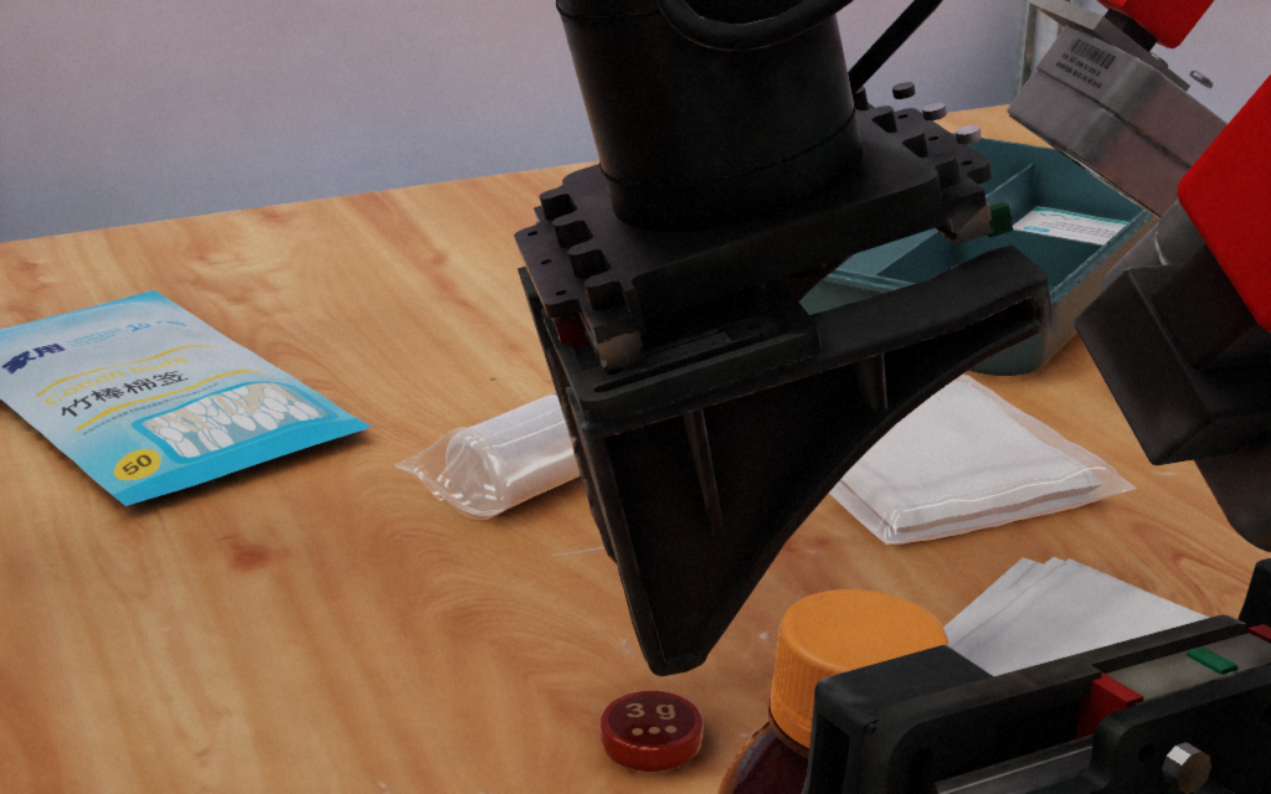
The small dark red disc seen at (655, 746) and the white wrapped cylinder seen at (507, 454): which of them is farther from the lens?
the white wrapped cylinder
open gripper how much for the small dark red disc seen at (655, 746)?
About 1.0 inches across.
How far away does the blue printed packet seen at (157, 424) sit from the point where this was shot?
Looks like 22.9 inches.
